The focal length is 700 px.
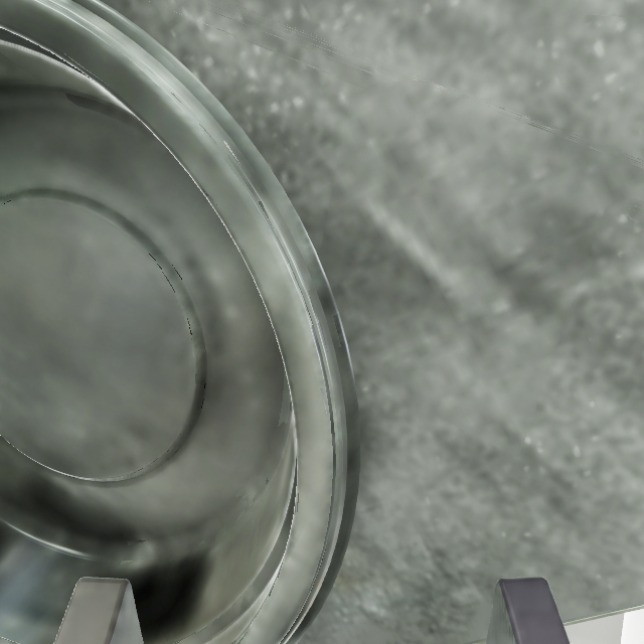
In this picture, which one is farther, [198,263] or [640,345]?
[198,263]

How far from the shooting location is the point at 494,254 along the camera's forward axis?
15.2 cm

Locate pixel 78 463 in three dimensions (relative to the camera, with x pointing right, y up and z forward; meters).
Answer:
(-0.070, -0.041, 0.203)

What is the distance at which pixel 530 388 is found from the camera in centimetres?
15.9

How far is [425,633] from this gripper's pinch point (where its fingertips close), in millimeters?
92

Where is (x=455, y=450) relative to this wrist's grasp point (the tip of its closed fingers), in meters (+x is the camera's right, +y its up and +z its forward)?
(0.033, 0.013, 0.059)

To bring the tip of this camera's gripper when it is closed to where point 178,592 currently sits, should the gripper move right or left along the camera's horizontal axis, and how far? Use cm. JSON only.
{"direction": "left", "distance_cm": 3.8}

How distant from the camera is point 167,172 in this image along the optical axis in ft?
0.552

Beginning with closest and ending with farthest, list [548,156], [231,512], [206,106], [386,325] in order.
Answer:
[206,106] → [548,156] → [386,325] → [231,512]

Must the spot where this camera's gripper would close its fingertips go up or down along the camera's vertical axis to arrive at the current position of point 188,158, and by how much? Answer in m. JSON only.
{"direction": "up", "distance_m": 0.072}

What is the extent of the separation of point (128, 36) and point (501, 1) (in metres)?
0.071

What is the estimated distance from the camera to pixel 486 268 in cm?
15.4

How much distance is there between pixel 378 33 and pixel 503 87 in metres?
0.028

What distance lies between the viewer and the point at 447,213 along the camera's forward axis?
0.153 m

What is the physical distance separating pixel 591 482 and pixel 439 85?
95mm

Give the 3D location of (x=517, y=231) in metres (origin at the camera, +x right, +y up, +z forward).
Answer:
(0.042, 0.019, 0.149)

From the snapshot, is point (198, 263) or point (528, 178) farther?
point (198, 263)

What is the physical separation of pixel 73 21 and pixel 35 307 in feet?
0.302

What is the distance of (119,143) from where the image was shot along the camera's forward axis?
170mm

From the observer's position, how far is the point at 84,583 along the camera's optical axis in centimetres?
9.9

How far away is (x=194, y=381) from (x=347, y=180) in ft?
0.216

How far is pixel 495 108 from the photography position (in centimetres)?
14.3

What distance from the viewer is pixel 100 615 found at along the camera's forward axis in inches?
3.73

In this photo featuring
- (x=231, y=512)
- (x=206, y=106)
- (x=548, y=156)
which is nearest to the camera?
(x=206, y=106)

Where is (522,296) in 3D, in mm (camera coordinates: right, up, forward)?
(44, 6, 153)

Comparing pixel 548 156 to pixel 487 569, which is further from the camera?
pixel 487 569
